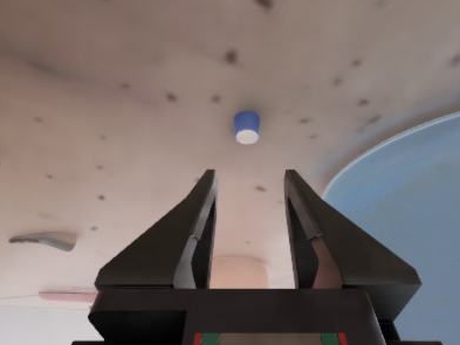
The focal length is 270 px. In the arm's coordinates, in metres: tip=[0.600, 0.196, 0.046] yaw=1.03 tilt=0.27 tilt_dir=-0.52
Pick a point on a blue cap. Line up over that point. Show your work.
Blue cap: at (246, 128)
Where the gripper would land: (249, 109)
Offset right in the image ≈ -0.002 m
Offset up in the image ≈ -0.002 m
Image right, in the arm's axes = (cos(yaw), sin(yaw)) = (cos(1.03), sin(1.03)) = (0.515, 0.857)
Image up, in the arm's axes = (-sin(yaw), cos(yaw)) = (-0.857, 0.515)
Move = offset right × image right + offset up × image up = -0.002 × (0.515, 0.857) + (-0.002) × (-0.857, 0.515) = (0.001, -0.003) m
Goal = tip + move = (0.600, 0.196) + (0.001, -0.003) = (0.601, 0.193) m
Distance to move = √(0.001² + (-0.003)²) = 0.003 m
Already lined up (within 0.02 m)? 0.003 < 0.02, so yes
